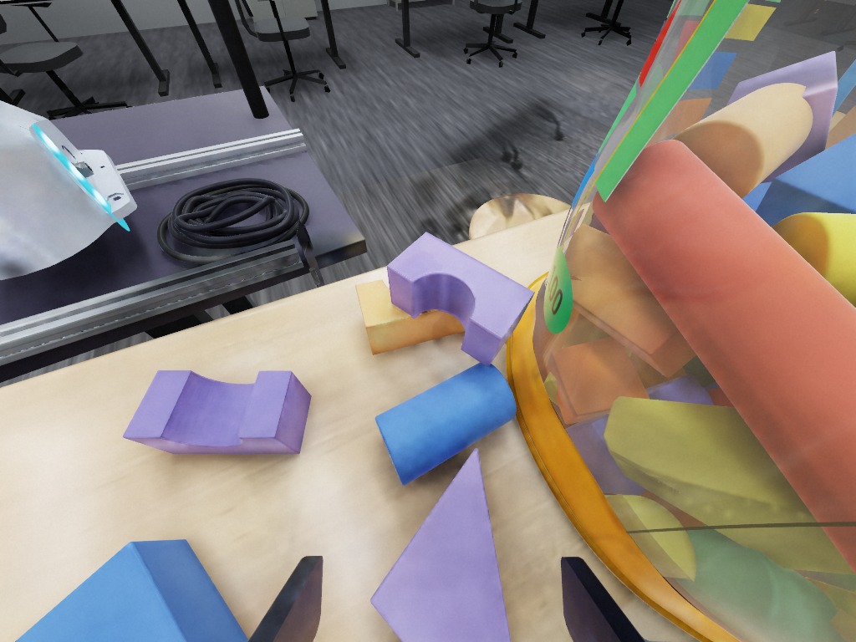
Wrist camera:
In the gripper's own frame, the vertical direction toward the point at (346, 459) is up.
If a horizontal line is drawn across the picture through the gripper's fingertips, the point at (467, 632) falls below it.
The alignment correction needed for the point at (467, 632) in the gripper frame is 1.1cm to the right and 3.0cm down.
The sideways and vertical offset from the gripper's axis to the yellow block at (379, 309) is 3.6cm to the left and 10.4cm up.
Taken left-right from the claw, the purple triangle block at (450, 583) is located 0.5cm to the right.
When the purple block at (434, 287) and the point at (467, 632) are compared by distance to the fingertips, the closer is the point at (467, 632).
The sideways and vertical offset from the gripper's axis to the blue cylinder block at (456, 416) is 1.1cm to the right and 4.2cm up.
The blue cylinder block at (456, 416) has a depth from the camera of 16.1cm.
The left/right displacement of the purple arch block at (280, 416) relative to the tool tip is 8.1cm to the left.
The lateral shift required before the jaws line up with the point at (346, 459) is 5.3cm to the left.
